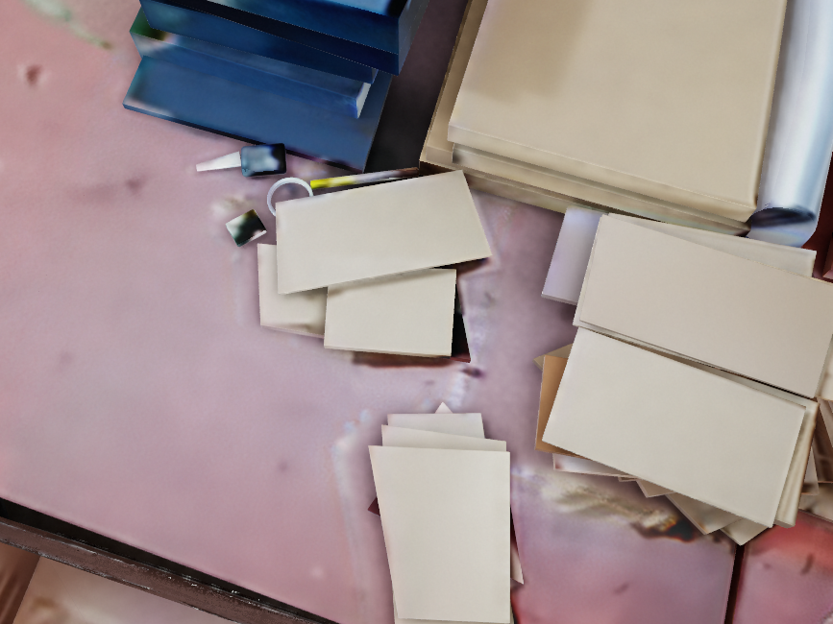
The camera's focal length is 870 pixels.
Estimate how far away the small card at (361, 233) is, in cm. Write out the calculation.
Real size ~ 15.7 cm
Edge pixels: (276, 249), (477, 213)
Apparent size = sqrt((477 - 276)**2 + (249 - 213)**2) = 204 px
Distance = focal length * real size / apparent size = 870 * 15.7 / 204 = 67.0 cm
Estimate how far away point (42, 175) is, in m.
0.74
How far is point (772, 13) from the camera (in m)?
0.64
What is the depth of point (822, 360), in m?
0.55
